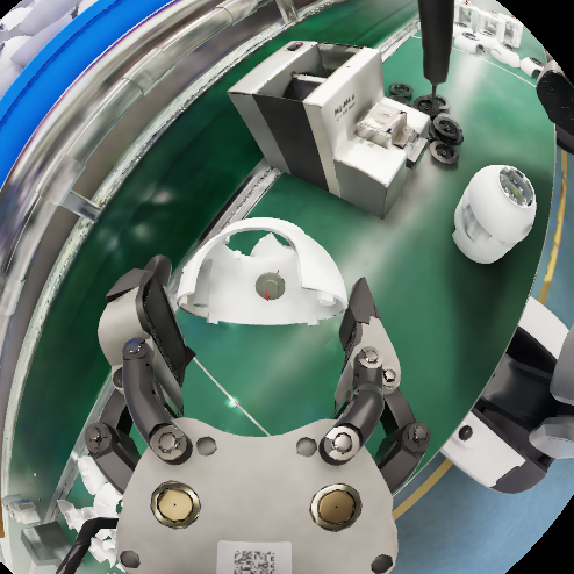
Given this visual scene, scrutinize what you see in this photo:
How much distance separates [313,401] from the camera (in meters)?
0.25

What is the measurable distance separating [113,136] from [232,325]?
2.589ft

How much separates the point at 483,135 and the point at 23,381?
46.13 inches

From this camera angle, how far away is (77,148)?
13.4 centimetres

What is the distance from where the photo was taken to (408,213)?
0.878ft

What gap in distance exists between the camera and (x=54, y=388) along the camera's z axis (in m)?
0.38

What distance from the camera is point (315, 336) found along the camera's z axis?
0.865 ft

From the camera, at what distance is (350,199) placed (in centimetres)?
27.8

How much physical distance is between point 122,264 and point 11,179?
288mm

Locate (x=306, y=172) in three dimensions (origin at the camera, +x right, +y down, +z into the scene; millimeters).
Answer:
(25, -136, 287)

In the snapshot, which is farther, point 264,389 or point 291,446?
point 264,389

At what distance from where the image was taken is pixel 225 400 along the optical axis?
271 mm

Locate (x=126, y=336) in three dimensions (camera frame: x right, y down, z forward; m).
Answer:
(-0.054, 0.017, 0.074)

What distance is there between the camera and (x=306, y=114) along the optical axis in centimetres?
18.4

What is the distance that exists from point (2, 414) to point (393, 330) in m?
1.43

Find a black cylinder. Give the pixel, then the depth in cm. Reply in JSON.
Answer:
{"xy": [431, 62], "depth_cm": 15.6}

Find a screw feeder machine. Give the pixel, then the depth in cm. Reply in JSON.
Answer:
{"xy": [325, 128], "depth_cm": 18.8}

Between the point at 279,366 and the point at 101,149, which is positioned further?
the point at 101,149

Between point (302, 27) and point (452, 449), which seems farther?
point (452, 449)
